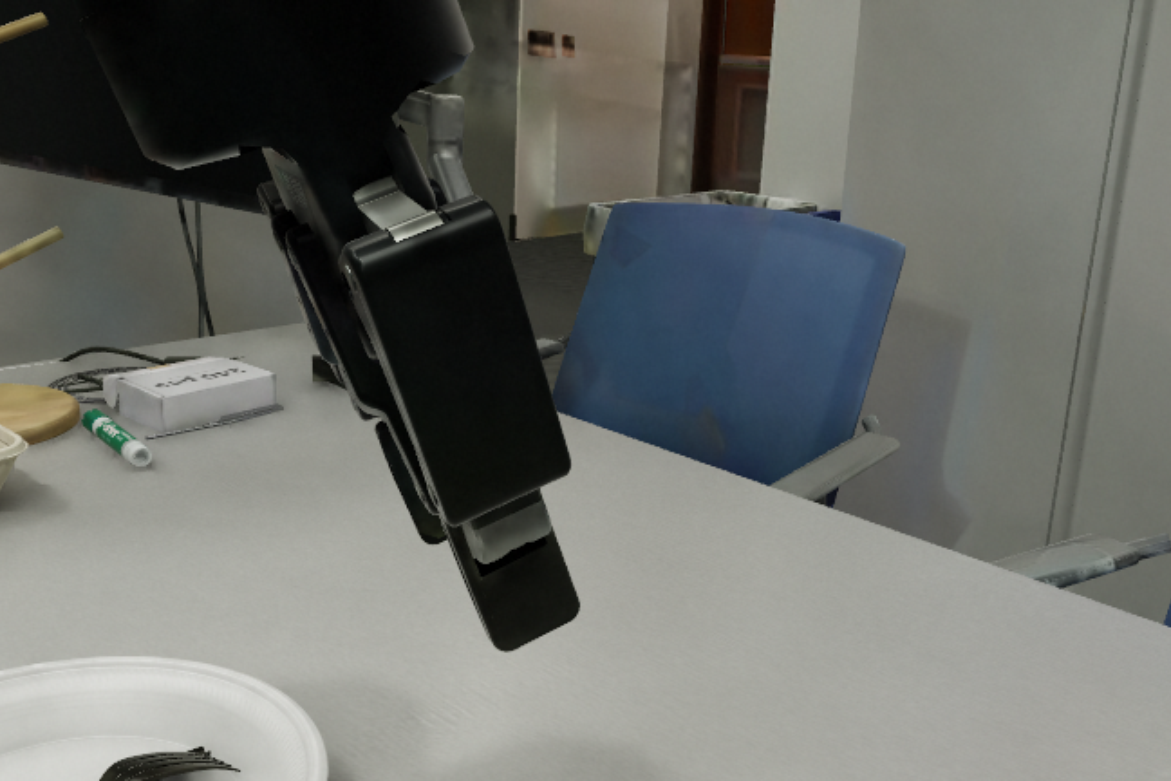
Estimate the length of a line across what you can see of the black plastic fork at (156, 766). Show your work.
Actual span ≈ 5.3 cm
Edges: (108, 766), (232, 766)
Span in the image = 232 − 108 = 124 px
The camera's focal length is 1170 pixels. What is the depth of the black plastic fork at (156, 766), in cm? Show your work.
Distance from the camera = focal length × actual span / span in the image = 1170 × 5.3 / 124 = 50.0 cm
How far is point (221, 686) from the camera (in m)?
0.579
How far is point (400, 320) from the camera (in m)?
0.204
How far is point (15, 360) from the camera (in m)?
1.742
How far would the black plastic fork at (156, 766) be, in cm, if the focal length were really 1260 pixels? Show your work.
Distance from the camera = focal length × actual span / span in the image = 1260 × 5.3 / 124 = 53.9 cm
